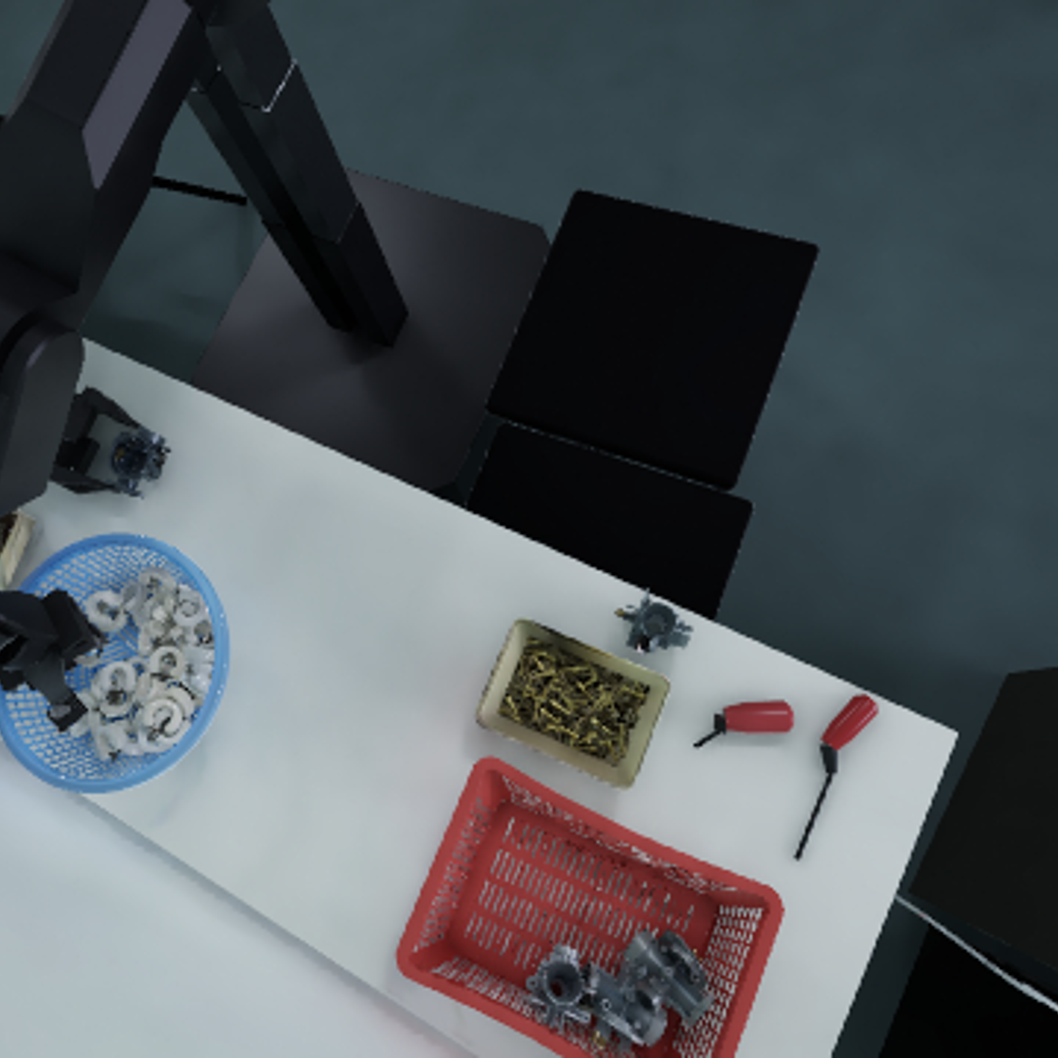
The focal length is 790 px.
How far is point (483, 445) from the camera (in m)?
1.54
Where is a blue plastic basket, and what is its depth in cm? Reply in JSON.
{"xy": [36, 765], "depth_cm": 84.1}
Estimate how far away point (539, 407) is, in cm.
128.9
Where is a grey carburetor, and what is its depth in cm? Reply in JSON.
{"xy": [639, 633], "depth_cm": 79.8}
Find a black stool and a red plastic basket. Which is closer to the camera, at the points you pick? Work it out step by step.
Black stool: pixel (715, 318), depth ≈ 126.8 cm
Red plastic basket: pixel (765, 930), depth ≈ 70.2 cm
Comparison: 70.2 < 126.8
Closer: red plastic basket
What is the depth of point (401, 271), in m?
1.58
